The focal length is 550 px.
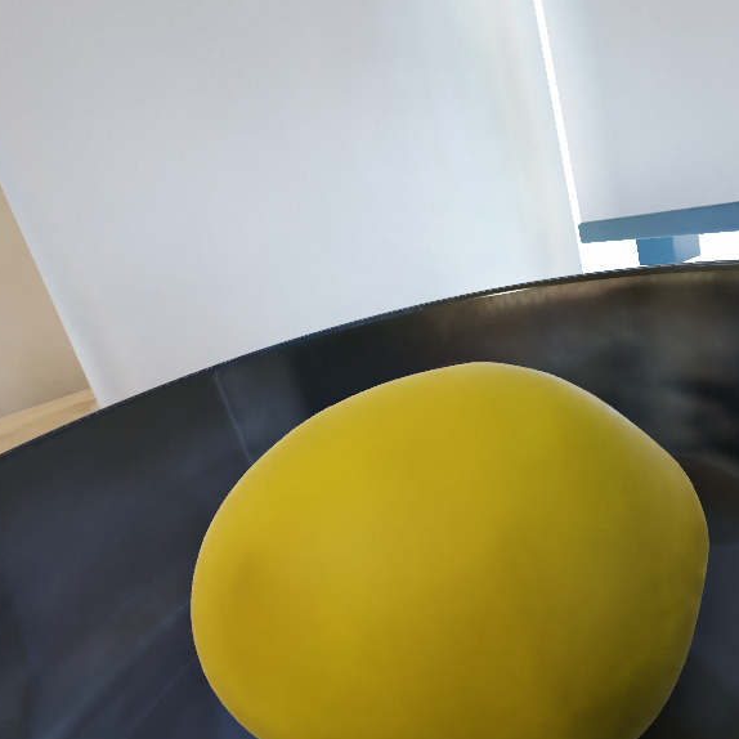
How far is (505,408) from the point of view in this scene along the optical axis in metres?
0.07

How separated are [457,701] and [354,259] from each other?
36.0 centimetres

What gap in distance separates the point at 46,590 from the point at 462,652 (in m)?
0.11

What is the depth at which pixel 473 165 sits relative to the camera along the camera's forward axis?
0.41 metres

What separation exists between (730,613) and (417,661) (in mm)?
66

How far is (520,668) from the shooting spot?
0.06 metres

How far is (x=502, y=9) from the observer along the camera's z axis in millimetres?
398

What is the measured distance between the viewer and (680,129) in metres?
0.31

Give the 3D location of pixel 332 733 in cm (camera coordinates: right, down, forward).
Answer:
(-0.3, 4.2, 6.4)

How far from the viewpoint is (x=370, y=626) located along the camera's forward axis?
60 mm

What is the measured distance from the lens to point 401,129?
391 millimetres

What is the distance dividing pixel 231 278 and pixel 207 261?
0.058ft

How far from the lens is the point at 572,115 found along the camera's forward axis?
39.3 cm

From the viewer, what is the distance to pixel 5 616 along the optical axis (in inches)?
4.70

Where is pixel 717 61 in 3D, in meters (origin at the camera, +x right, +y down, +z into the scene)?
(0.192, -0.167, 0.277)

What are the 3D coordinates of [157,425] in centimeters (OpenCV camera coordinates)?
(-5.6, 1.5, 15.7)
